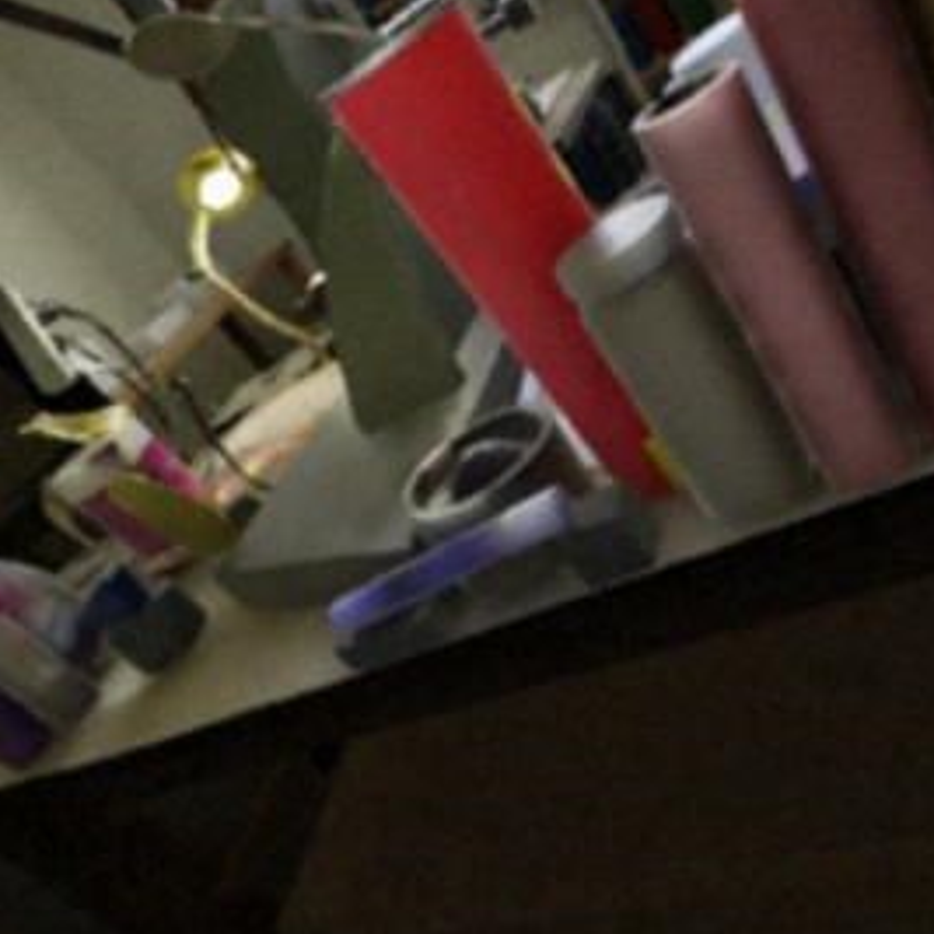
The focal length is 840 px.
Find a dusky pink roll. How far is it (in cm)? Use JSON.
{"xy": [704, 166], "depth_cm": 27.5}
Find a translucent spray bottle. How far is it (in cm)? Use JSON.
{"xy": [43, 687], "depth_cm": 64.7}
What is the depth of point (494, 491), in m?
0.411
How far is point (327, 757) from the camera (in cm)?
201.0
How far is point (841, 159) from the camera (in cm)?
26.9
